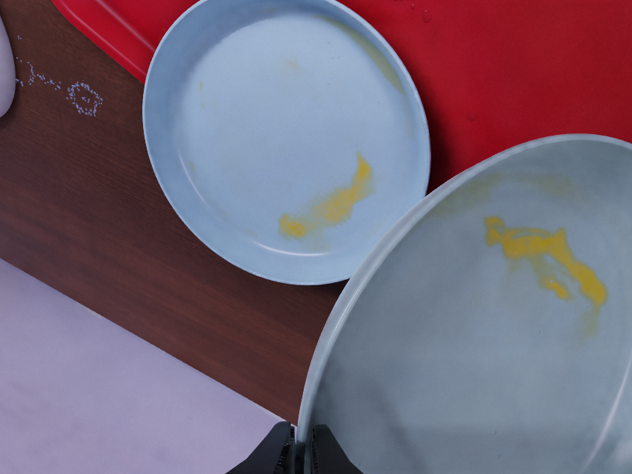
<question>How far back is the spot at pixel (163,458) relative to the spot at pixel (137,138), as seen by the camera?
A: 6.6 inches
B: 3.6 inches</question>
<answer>B</answer>
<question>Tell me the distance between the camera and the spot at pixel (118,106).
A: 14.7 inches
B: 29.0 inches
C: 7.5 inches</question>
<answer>A</answer>
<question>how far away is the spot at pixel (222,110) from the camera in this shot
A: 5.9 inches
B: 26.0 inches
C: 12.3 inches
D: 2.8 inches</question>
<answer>C</answer>
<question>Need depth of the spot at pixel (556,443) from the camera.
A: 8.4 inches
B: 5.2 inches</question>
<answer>A</answer>
